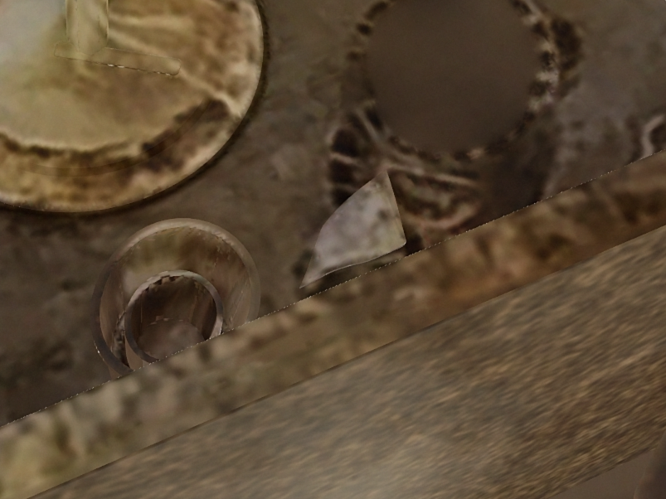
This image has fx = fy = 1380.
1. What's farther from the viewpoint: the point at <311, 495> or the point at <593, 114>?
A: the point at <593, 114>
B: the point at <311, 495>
A
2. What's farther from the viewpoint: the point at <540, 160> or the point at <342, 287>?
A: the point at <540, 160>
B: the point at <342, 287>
A
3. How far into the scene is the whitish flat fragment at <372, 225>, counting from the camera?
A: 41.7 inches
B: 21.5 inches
B
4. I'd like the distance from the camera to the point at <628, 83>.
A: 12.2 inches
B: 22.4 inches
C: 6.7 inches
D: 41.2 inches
B
